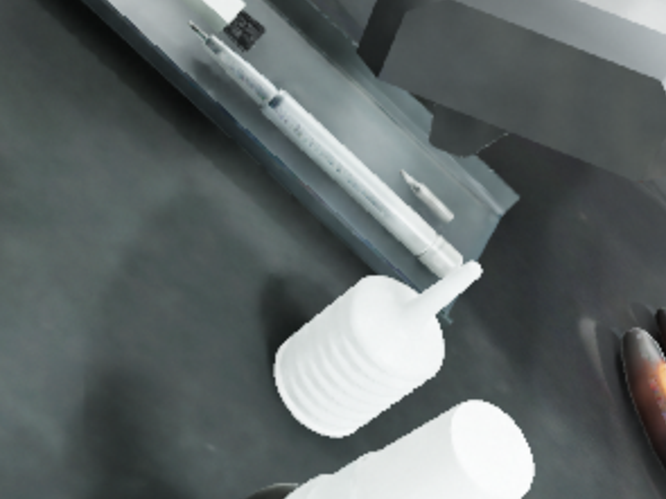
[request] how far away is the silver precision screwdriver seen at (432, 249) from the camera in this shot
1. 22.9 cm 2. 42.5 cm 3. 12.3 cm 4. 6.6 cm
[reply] 2
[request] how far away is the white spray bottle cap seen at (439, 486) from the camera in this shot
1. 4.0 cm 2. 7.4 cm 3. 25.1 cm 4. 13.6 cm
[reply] 3
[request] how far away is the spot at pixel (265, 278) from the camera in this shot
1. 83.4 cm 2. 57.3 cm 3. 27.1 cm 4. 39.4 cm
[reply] 4
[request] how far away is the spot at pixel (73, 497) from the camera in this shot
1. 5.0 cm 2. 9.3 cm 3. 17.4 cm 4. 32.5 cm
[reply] 4
